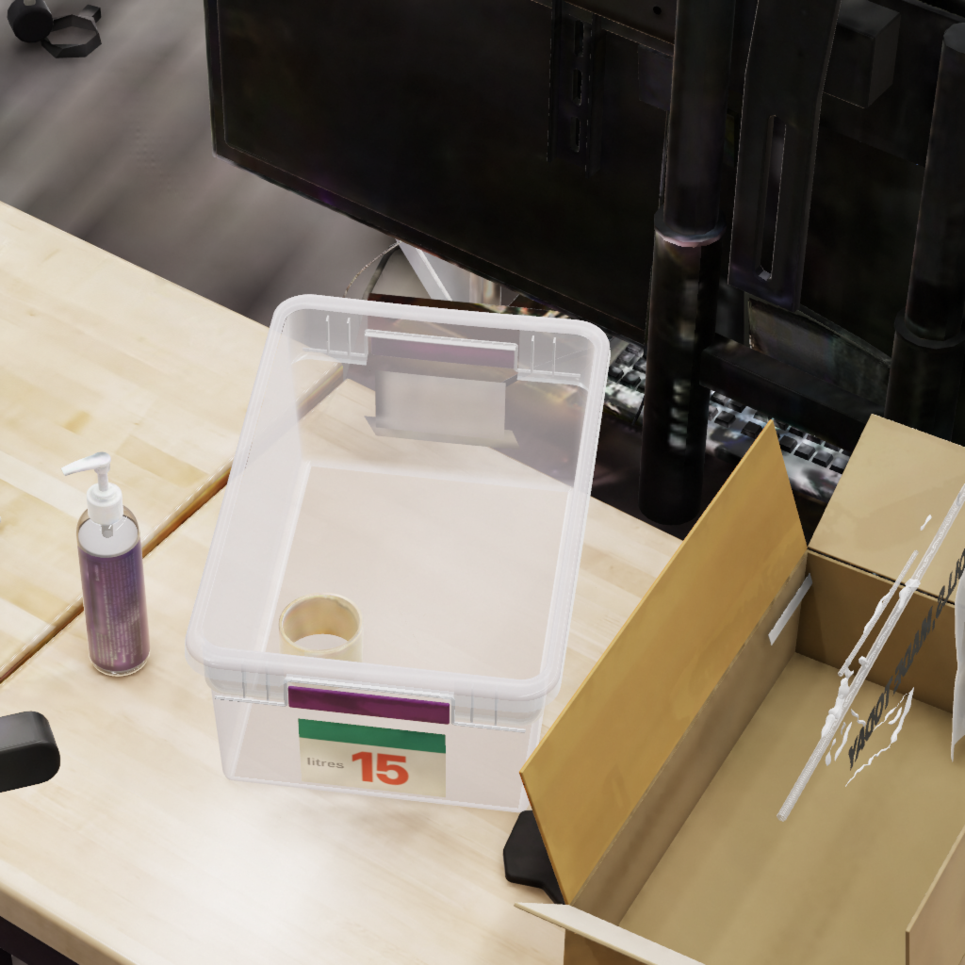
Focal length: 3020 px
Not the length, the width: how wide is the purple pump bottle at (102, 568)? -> 5 centimetres.
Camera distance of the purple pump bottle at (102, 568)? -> 225 centimetres.
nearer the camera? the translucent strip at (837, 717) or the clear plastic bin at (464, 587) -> The translucent strip.
